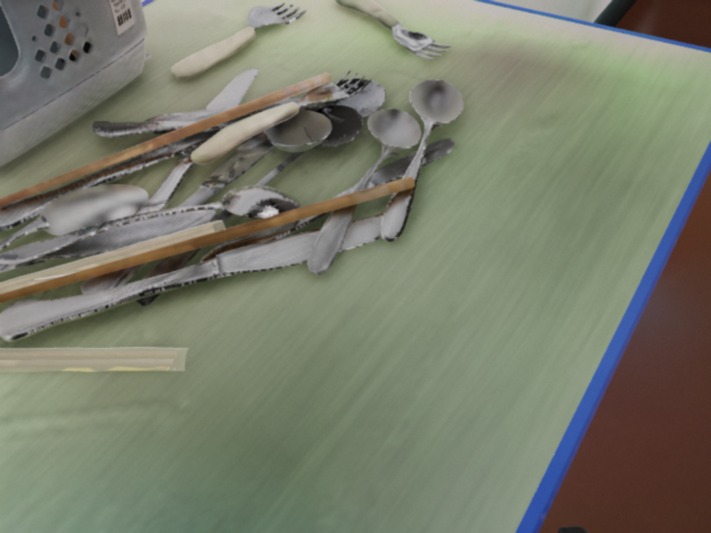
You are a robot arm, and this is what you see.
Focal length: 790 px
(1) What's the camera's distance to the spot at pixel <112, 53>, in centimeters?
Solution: About 55.1 centimetres
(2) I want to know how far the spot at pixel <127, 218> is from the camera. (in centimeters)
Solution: About 44.3 centimetres
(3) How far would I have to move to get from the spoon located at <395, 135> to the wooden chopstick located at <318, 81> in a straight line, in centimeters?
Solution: About 6.9 centimetres
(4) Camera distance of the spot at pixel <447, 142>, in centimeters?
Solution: About 52.0 centimetres
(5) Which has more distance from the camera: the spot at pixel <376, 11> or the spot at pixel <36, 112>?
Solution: The spot at pixel <376, 11>
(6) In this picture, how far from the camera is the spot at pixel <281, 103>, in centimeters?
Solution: About 55.7 centimetres
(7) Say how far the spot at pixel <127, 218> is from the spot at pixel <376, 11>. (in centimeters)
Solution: About 31.2 centimetres
